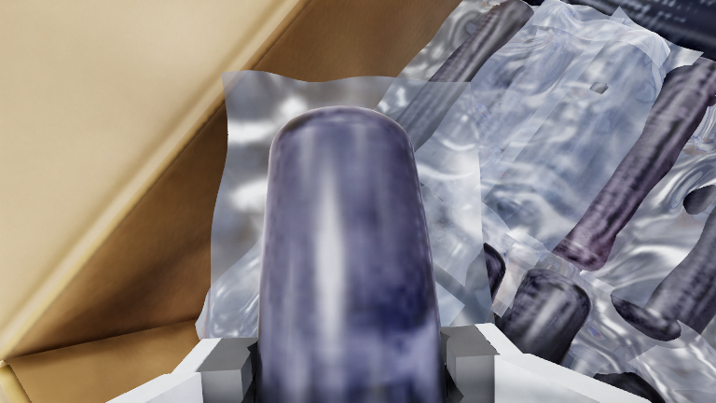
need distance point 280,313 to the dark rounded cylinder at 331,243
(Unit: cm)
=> 1.9
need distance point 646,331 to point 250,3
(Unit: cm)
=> 23.7
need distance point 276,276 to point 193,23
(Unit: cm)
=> 9.1
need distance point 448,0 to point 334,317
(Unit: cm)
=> 22.7
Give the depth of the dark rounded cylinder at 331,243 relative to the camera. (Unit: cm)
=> 6.9
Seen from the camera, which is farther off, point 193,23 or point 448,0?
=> point 448,0
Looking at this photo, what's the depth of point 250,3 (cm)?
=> 11.2
